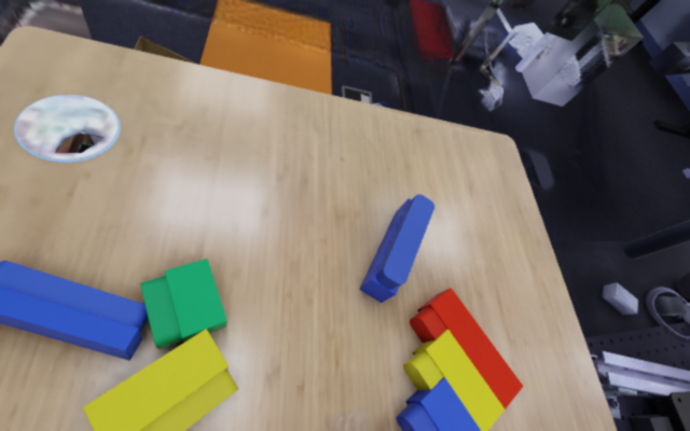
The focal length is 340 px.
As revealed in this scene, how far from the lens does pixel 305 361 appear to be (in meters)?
0.337

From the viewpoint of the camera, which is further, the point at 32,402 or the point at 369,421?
the point at 369,421

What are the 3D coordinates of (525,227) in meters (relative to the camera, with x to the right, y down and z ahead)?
(0.286, 0.020, 0.530)

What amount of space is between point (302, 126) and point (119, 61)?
24.4 centimetres

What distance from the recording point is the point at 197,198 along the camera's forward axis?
379 mm

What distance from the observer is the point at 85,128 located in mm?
372

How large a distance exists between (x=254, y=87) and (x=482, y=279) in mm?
418

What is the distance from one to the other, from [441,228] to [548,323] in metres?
0.191

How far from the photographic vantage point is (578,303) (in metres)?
0.595

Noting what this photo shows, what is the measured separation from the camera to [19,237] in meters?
0.308

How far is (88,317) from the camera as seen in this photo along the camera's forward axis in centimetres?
27.0

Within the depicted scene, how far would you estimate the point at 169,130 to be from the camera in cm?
40.7

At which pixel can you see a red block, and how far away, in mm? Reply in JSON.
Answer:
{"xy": [424, 324], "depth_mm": 366}

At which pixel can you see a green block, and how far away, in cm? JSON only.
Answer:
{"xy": [195, 301], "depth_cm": 30.1}

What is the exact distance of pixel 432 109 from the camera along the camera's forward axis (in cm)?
188.0

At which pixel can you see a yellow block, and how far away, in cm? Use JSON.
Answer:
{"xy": [428, 364], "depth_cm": 34.5}

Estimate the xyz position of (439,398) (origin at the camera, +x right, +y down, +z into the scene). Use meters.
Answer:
(0.093, 0.180, 0.331)

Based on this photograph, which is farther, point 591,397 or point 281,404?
point 591,397

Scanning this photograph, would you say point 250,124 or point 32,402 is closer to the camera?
point 32,402

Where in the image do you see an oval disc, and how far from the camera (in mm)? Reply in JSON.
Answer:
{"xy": [59, 123], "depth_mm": 365}

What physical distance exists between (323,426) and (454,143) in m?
0.457
